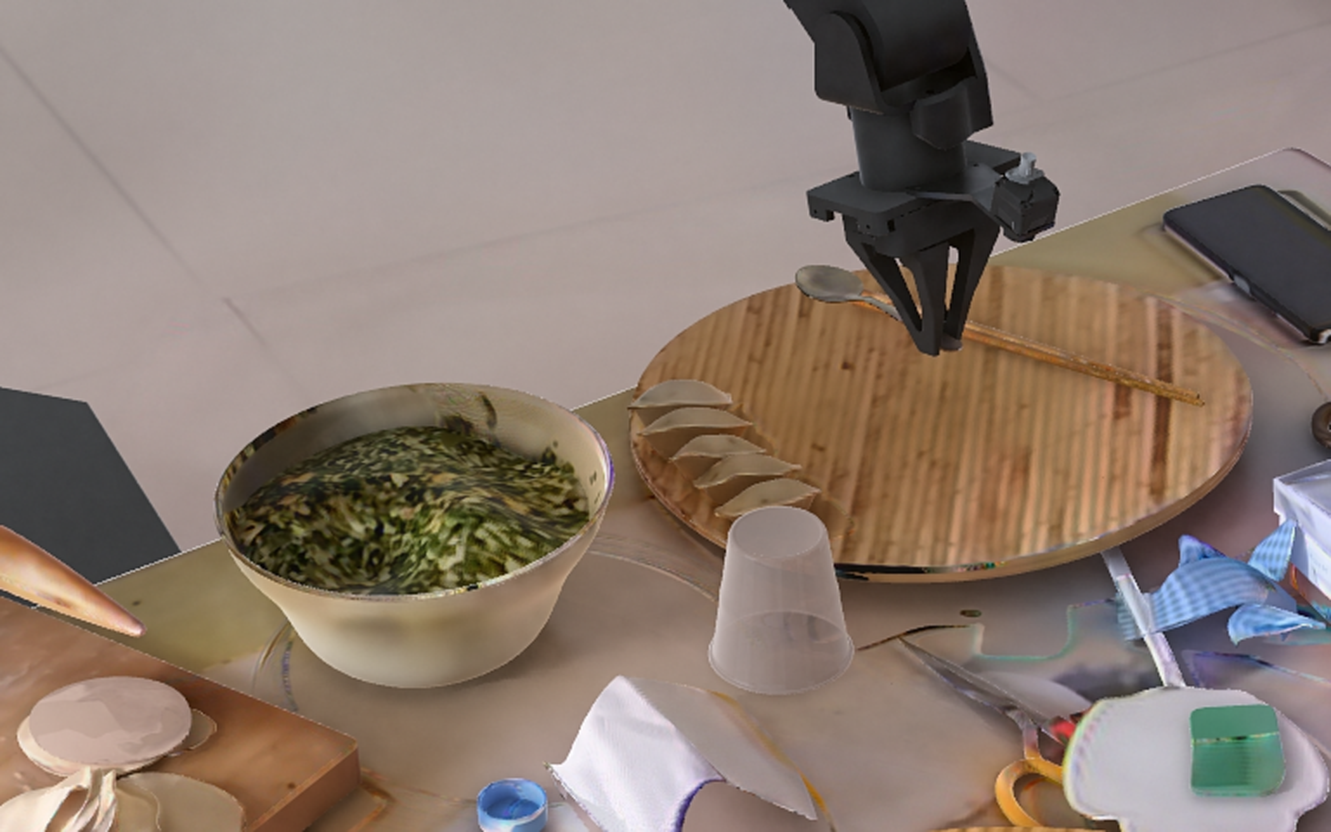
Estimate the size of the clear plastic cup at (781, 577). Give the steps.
True size ≈ 9.5 cm
Endpoints: (781, 506), (781, 695)
Apparent size = 695 − 506 = 189 px
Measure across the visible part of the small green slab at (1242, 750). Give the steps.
True size ≈ 4.3 cm
Endpoints: (1192, 752), (1282, 749)
Apparent size = √((1282 − 1192)² + (752 − 749)²) = 90 px
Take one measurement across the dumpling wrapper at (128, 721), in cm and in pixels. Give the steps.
True size ≈ 8.1 cm
Endpoints: (29, 721), (192, 721)
Apparent size = 192 − 29 = 163 px
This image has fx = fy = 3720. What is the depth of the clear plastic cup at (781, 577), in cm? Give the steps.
Distance = focal length × true size / apparent size = 3720 × 9.5 / 189 = 187.0 cm
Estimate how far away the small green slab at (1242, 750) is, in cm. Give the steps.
Distance = focal length × true size / apparent size = 3720 × 4.3 / 90 = 177.7 cm
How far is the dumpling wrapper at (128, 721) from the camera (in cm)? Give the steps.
Distance = focal length × true size / apparent size = 3720 × 8.1 / 163 = 184.9 cm
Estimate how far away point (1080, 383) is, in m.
2.073
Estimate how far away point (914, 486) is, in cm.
198.8
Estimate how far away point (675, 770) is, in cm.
174.7
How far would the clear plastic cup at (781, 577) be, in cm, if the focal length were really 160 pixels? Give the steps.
Distance = focal length × true size / apparent size = 160 × 9.5 / 189 = 8.0 cm
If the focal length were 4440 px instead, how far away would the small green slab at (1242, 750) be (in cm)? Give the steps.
Distance = focal length × true size / apparent size = 4440 × 4.3 / 90 = 212.1 cm
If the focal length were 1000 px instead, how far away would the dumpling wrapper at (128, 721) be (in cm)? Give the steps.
Distance = focal length × true size / apparent size = 1000 × 8.1 / 163 = 49.7 cm
